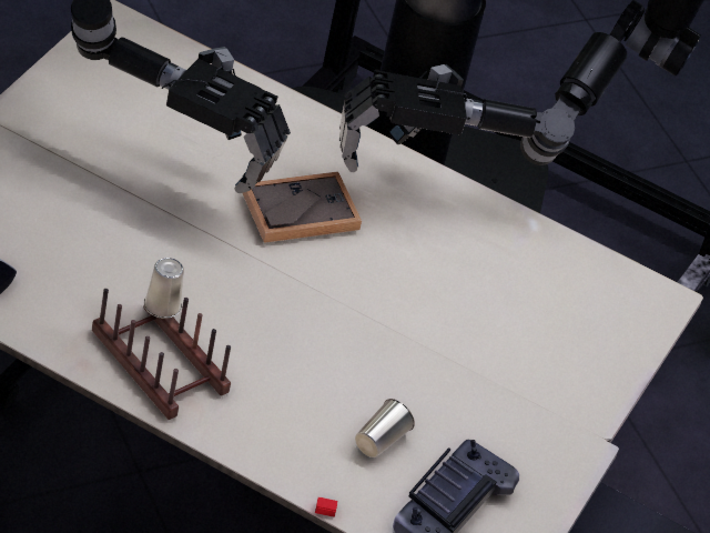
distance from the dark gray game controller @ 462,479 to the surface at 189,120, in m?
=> 0.89 m
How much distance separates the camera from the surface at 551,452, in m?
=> 3.86 m
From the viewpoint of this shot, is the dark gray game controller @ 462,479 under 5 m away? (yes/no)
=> yes
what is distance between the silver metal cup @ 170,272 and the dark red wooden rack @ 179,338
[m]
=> 0.11 m
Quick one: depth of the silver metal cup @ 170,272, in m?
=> 3.84 m
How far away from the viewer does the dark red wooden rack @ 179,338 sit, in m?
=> 3.86 m
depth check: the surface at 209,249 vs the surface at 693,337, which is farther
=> the surface at 693,337
